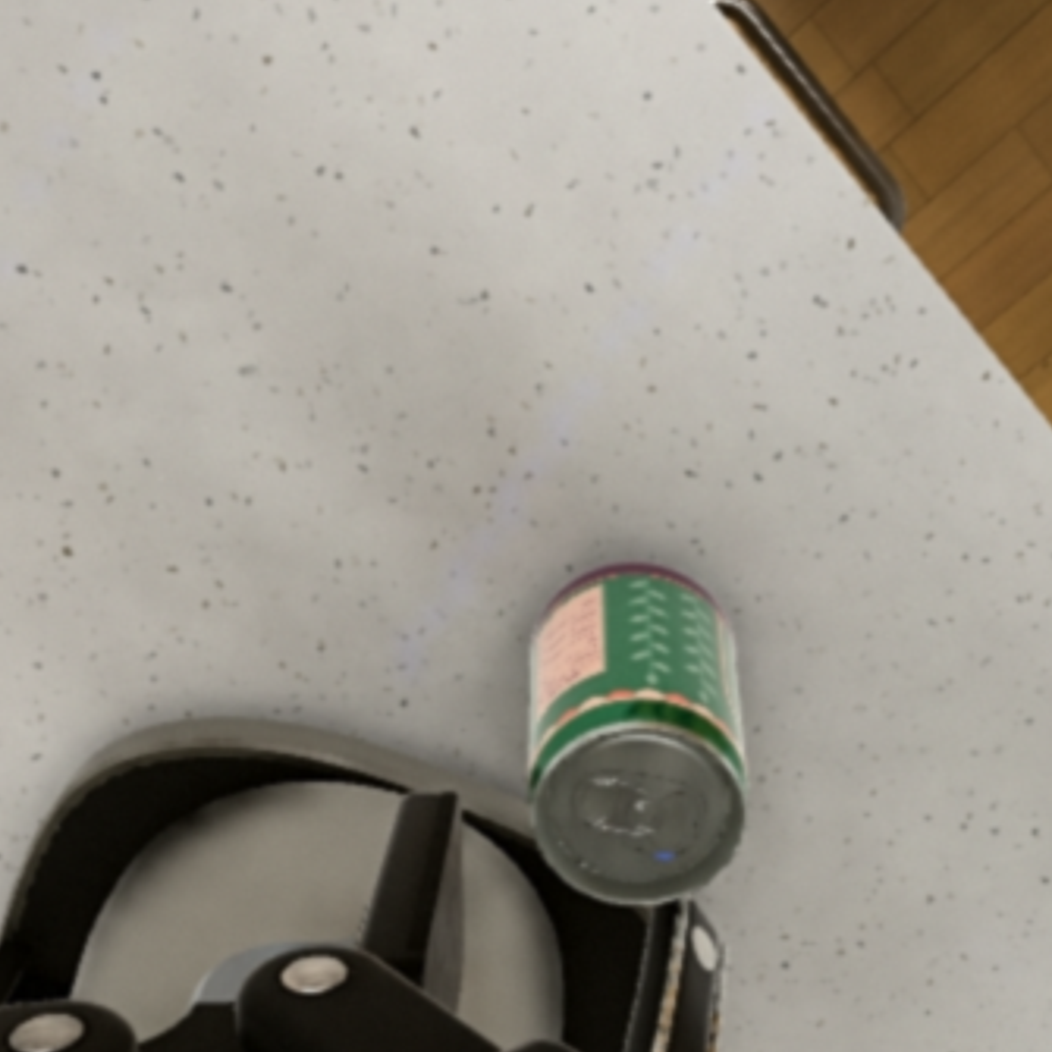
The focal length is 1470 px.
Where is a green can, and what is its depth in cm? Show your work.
Position in the image: (661, 642)
Endpoints: (531, 733), (740, 733)
Apparent span = 740 - 531 = 209 px
Actual span ≈ 5.1 cm
Depth = focal length * actual span / apparent span = 1470 * 5.1 / 209 = 35.9 cm
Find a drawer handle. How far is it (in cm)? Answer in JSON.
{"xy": [808, 86], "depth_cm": 44.5}
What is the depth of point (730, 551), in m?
0.41
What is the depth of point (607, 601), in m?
0.39
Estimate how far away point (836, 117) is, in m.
0.45
